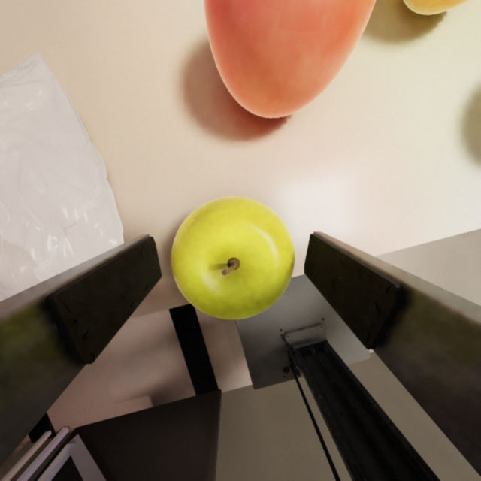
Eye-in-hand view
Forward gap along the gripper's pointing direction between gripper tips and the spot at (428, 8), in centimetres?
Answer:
Around 6.5 cm.
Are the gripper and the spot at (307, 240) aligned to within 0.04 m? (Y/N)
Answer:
N.
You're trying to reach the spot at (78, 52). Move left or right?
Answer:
Left.
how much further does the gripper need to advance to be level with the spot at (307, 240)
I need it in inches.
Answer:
Around 1.4 in.
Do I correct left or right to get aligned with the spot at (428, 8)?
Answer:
Right.
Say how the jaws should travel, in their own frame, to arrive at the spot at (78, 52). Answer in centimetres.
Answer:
Left: 10.4 cm; up: 12.1 cm; forward: 7.1 cm.
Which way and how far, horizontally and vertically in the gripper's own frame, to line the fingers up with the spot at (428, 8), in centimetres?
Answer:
Right: 13.1 cm; up: 14.5 cm.
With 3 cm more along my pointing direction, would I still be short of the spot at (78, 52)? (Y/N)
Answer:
Y.
